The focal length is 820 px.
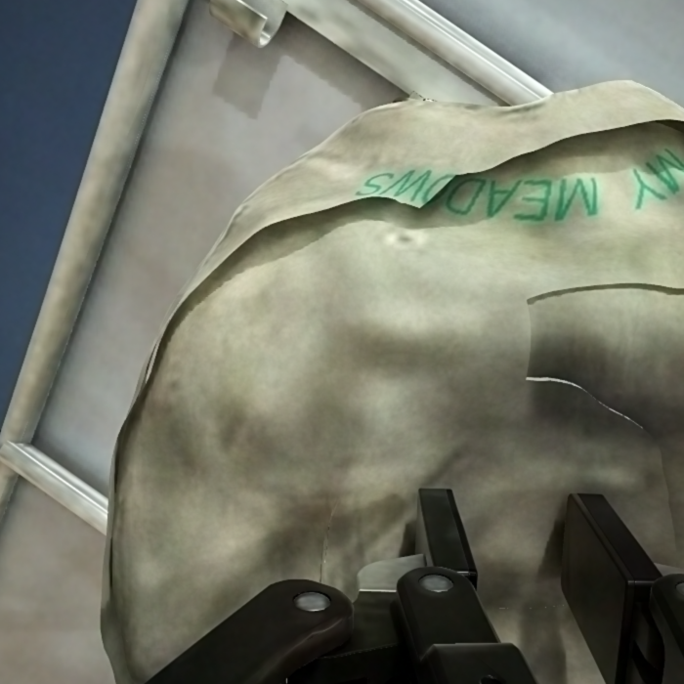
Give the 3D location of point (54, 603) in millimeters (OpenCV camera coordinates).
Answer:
(-203, 184, 579)

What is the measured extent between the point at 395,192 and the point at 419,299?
2.3 centimetres

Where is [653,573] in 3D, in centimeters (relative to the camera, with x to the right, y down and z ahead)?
(5.0, 3.7, 13.1)

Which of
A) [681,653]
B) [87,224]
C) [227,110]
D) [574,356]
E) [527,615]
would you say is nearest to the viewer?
[681,653]

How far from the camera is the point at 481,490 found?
168 millimetres

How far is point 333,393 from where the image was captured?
16.0 cm

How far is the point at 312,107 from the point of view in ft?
1.072

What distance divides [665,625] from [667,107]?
0.104 m

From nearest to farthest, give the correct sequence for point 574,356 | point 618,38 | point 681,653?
point 681,653
point 574,356
point 618,38

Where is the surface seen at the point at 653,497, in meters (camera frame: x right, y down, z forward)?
(0.062, 0.031, 0.162)

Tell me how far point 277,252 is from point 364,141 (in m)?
0.032

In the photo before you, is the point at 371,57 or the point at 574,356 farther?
the point at 371,57

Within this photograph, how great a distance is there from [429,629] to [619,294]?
0.074 meters

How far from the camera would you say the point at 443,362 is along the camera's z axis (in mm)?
153

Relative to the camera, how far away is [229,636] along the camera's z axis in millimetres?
107

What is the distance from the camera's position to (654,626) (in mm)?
121

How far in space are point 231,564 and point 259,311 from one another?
54 millimetres

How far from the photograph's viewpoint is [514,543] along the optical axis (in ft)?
0.563

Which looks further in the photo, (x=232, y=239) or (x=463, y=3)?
(x=463, y=3)

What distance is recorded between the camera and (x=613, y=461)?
0.163 meters

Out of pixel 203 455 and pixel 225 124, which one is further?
pixel 225 124

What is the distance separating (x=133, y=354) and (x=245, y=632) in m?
0.338

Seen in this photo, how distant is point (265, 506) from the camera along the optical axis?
17.0 cm
